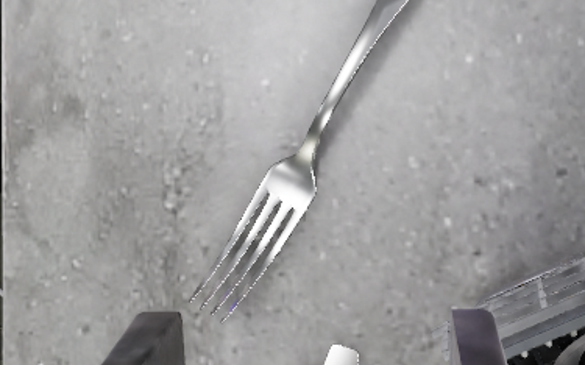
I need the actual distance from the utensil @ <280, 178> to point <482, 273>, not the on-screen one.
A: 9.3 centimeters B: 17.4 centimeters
A
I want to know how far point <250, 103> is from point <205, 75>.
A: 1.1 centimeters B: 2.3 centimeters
B
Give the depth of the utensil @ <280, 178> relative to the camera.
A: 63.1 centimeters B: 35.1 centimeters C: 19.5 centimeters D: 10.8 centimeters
B
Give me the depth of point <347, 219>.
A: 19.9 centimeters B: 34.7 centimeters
B
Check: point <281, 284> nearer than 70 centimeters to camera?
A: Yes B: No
A
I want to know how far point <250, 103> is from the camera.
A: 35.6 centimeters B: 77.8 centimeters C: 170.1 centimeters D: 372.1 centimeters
A
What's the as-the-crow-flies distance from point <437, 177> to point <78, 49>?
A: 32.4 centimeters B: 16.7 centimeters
B
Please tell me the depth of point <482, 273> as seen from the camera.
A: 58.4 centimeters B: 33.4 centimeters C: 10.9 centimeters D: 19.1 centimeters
B
